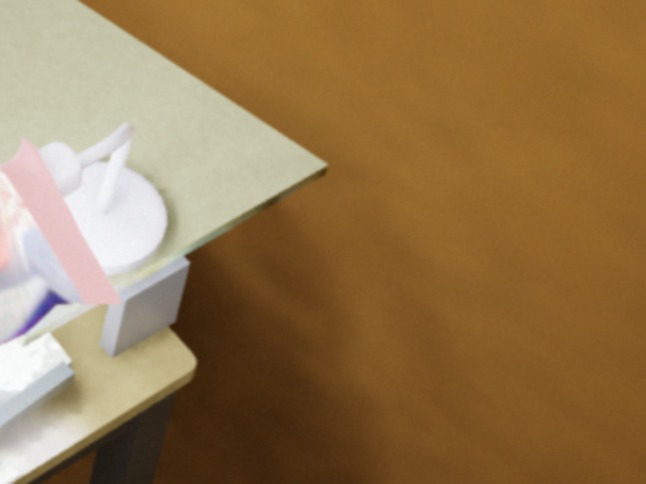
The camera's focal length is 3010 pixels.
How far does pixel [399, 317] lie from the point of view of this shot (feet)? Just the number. 8.9
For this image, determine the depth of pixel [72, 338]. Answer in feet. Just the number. 8.4
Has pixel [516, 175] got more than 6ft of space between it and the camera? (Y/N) Y.
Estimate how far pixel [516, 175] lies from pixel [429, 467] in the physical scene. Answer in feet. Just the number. 1.4
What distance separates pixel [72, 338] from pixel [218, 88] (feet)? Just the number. 0.9
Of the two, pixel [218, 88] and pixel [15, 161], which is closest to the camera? pixel [15, 161]
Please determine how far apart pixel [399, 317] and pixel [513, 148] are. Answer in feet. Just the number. 0.9
